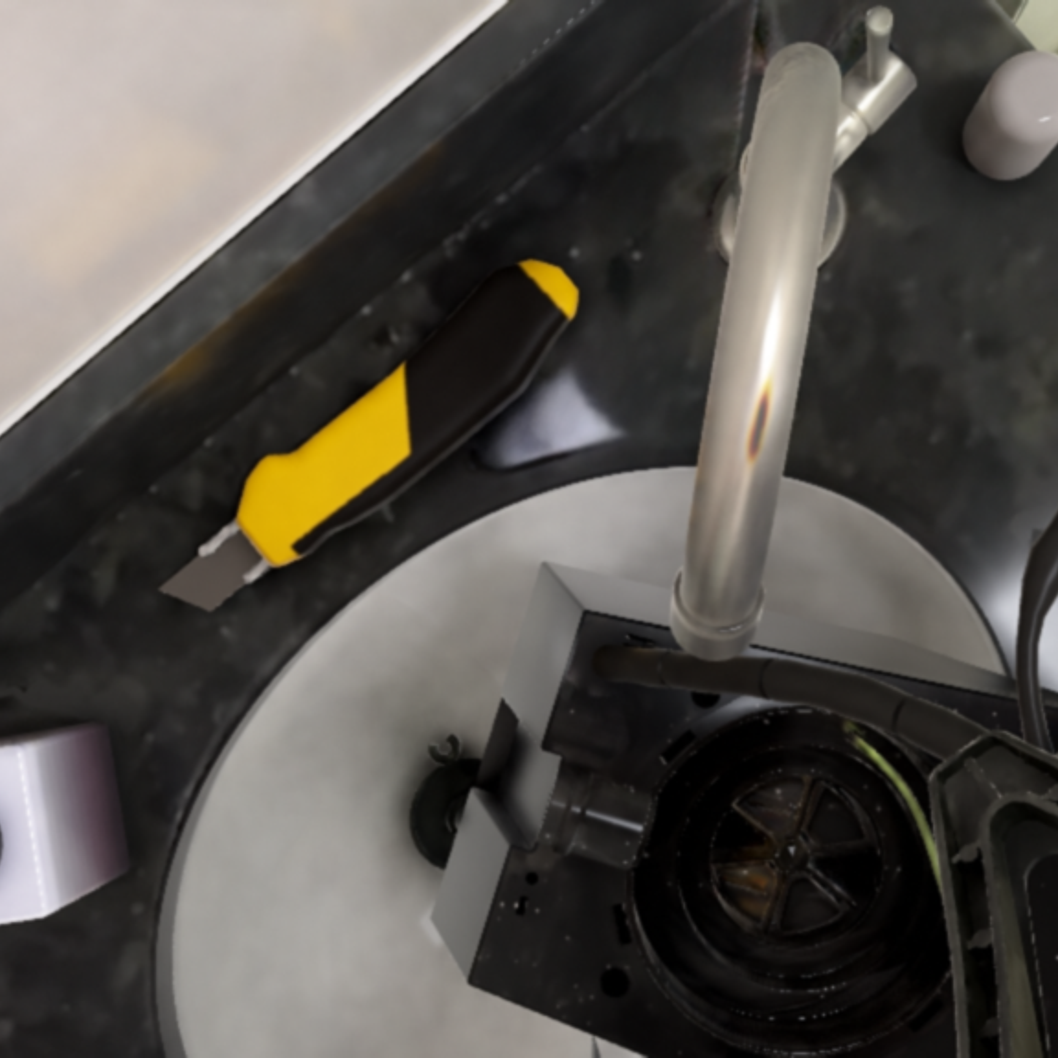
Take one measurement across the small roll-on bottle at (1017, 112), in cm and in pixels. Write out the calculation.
Actual size ≈ 2.8 cm
Opposite edges: (986, 86), (1055, 143)
Size in the image = sqrt((1055 - 986)^2 + (143 - 86)^2) = 89 px
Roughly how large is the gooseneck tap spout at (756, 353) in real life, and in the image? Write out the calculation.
Actual size ≈ 13.5 cm
Opposite edges: (707, 661), (807, 42)
Size in the image = sqrt((807 - 707)^2 + (661 - 42)^2) = 627 px
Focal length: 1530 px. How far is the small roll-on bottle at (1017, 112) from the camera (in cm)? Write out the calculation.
Distance = focal length * actual size / size in the image = 1530 * 2.8 / 89 = 48.1 cm
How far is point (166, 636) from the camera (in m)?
0.546
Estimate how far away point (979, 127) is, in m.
0.488
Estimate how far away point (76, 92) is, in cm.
33.2
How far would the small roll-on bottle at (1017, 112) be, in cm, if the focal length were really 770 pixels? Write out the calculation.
Distance = focal length * actual size / size in the image = 770 * 2.8 / 89 = 24.2 cm
